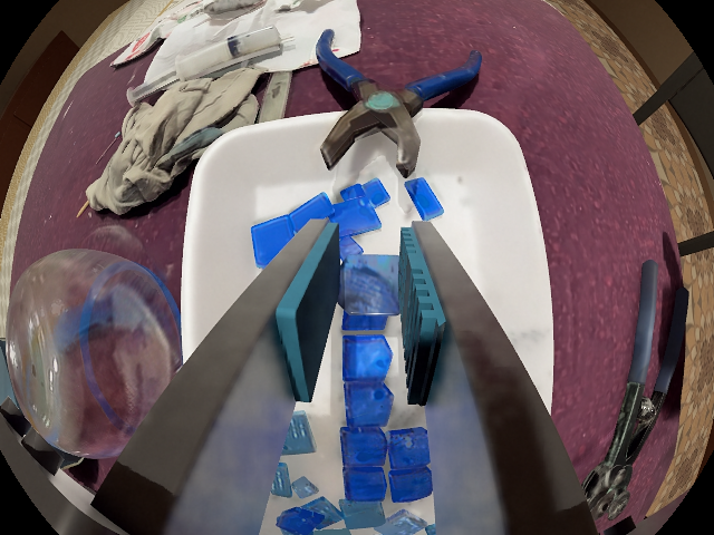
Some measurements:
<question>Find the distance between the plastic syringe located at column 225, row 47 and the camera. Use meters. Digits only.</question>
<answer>0.131</answer>
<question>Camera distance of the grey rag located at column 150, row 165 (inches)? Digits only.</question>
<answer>4.7</answer>
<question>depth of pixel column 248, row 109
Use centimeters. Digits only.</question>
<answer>13.9</answer>
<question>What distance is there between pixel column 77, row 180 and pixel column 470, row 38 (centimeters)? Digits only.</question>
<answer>36.3</answer>
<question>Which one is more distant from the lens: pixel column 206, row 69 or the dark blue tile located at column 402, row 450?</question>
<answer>pixel column 206, row 69</answer>
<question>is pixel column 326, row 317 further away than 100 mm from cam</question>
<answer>no</answer>
